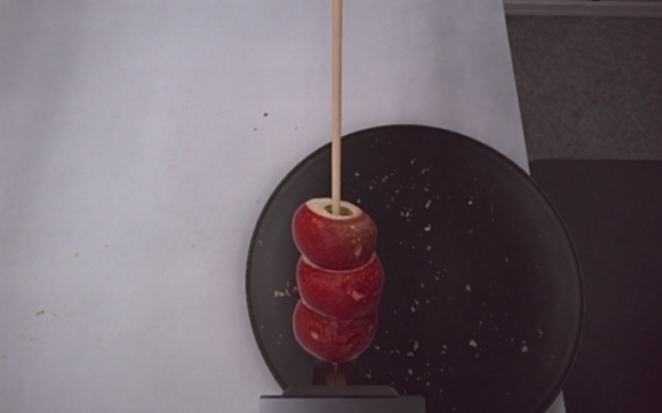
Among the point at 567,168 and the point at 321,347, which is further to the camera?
the point at 567,168

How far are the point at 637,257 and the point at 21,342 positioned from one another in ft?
2.29

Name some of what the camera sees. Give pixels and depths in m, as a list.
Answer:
- pale wooden skewer (335,36): 0.121 m
- red cored fruit (357,288): 0.137 m

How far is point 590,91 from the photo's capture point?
1074 mm

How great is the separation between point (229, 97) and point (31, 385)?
237 mm

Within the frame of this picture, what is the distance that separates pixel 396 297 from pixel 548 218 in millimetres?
112

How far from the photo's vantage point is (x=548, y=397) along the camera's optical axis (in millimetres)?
236

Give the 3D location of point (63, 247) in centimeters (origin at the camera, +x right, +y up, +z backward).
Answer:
(-18.6, -2.9, -29.3)

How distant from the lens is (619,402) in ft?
1.70

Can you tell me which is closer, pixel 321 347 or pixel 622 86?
pixel 321 347

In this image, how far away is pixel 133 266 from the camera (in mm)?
288

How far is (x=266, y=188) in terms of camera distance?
0.31 m

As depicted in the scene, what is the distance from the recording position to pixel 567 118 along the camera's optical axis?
1.05 meters

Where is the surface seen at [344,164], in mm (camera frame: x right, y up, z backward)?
(9, 29, -294)

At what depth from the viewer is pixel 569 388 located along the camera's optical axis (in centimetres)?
52.5

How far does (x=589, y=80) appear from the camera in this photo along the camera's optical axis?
3.563 feet

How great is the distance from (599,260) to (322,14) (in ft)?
1.64

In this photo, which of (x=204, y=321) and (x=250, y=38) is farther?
(x=250, y=38)
